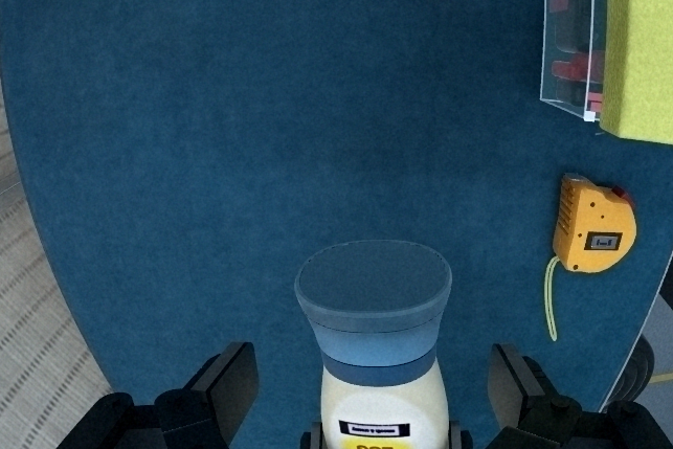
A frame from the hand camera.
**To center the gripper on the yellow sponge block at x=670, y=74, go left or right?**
My answer: right.

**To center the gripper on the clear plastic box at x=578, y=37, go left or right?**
My answer: right.

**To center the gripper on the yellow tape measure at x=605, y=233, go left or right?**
My answer: right.

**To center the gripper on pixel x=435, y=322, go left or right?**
My answer: right.

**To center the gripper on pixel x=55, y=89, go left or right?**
My answer: left.

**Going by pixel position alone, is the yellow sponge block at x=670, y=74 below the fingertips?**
No.

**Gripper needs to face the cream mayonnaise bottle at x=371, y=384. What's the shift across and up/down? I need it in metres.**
I'd say 0.001 meters to the left and 0.017 meters down.

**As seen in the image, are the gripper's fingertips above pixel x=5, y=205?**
No.

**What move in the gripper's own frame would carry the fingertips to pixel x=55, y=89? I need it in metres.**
The hand-frame displacement from the fingertips to pixel x=55, y=89 is 0.308 meters to the left, 0.170 meters up and 0.147 meters forward.

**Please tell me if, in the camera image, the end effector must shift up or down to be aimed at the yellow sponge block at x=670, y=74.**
Up.

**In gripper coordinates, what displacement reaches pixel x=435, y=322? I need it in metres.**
In the end effector's own frame, reaching pixel x=435, y=322 takes a move of 0.024 meters to the right, 0.012 meters up and 0.008 meters forward.

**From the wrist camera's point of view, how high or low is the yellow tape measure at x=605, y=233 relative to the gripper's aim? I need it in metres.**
You need 0.025 meters up.

